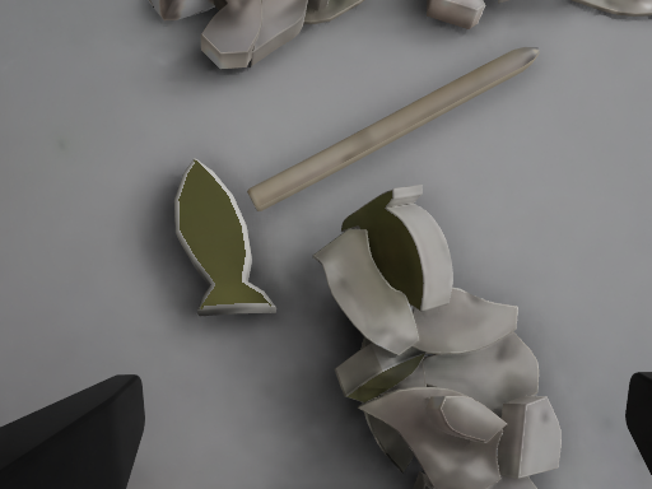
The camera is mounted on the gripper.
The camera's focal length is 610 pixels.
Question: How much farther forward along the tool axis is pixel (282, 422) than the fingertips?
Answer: 8.1 cm

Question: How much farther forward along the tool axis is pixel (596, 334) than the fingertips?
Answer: 9.6 cm

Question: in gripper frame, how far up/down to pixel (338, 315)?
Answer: Down: 2.1 cm

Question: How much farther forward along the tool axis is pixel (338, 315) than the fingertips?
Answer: 9.8 cm

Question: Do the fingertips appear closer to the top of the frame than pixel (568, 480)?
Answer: Yes

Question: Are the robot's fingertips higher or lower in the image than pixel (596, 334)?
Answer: Lower

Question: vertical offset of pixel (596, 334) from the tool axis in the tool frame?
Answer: Down: 2.7 cm

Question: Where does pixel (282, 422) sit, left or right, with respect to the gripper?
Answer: Left

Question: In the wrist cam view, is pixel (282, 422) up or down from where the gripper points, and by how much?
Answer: Down: 5.2 cm

